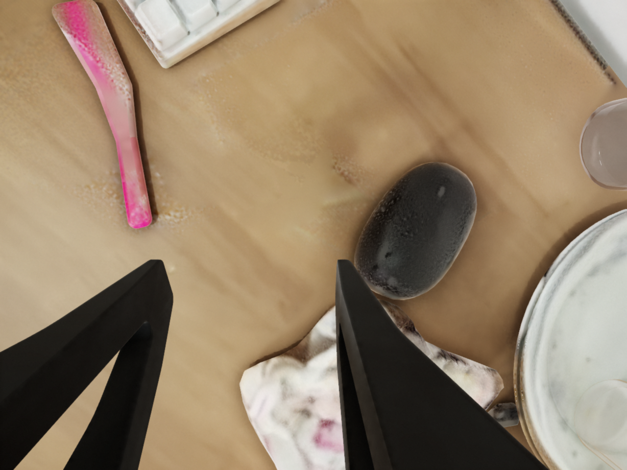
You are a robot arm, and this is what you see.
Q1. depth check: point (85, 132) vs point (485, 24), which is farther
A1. point (485, 24)

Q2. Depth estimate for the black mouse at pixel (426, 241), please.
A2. 251 mm

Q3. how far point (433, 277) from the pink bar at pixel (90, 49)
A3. 240 mm

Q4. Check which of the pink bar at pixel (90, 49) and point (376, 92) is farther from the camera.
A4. point (376, 92)

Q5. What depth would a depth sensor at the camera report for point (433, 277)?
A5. 256 mm

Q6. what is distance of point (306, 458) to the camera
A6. 258 mm

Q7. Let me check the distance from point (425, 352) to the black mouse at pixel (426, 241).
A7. 68 mm

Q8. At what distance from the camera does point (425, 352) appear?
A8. 255 mm

